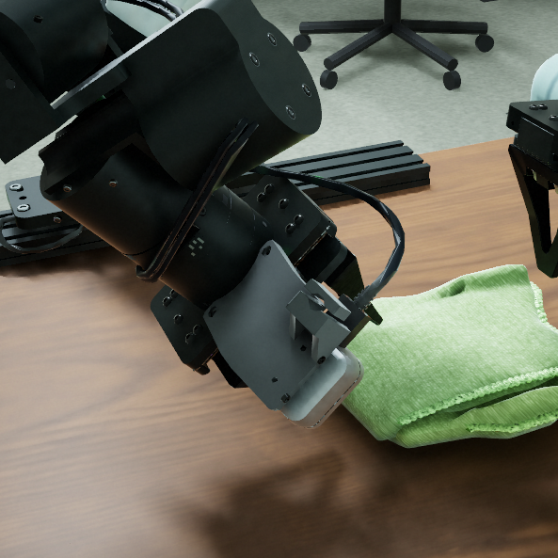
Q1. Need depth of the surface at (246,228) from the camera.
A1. About 516 mm from the camera.

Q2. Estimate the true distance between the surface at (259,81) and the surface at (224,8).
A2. Looks like 33 mm.

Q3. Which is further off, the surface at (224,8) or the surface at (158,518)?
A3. My answer is the surface at (158,518).

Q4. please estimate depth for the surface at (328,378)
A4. Roughly 485 mm from the viewpoint.

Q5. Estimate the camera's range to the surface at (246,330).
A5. That's 499 mm.

